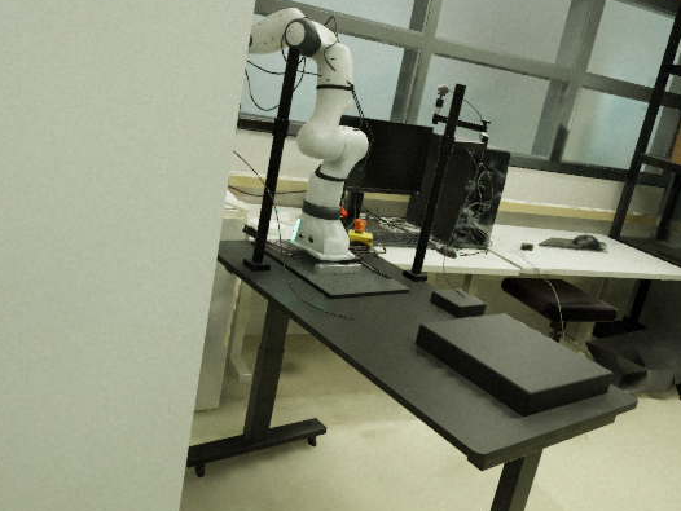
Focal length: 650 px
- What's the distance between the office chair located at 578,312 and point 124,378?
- 97.0in
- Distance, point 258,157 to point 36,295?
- 81.2in
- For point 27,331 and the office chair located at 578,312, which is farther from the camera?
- The office chair located at 578,312
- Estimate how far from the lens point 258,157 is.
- 121.1in
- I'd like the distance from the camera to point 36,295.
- 42.7in
